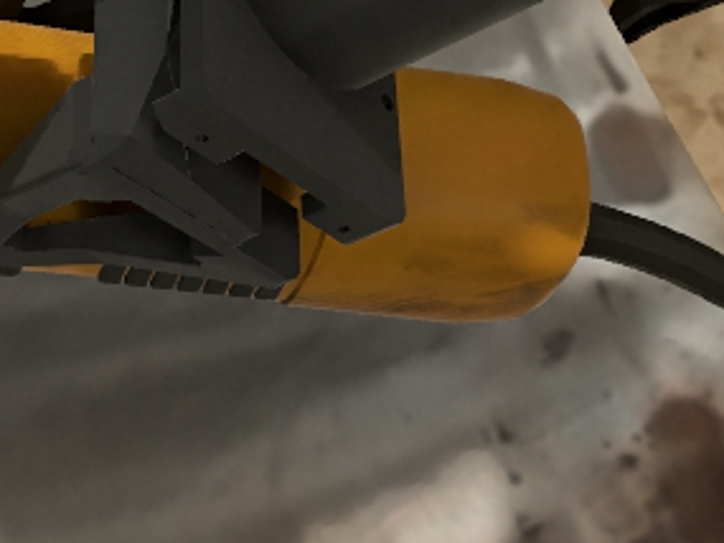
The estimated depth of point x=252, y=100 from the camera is 12.8 in.
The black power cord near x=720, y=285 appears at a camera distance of 18.1 in.
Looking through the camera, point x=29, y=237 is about 15.2 in away.
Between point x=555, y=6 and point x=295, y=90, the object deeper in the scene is point x=555, y=6.
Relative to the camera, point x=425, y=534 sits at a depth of 18.5 in.
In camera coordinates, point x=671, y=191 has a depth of 21.3 in.
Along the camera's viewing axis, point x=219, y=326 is 19.3 in out.
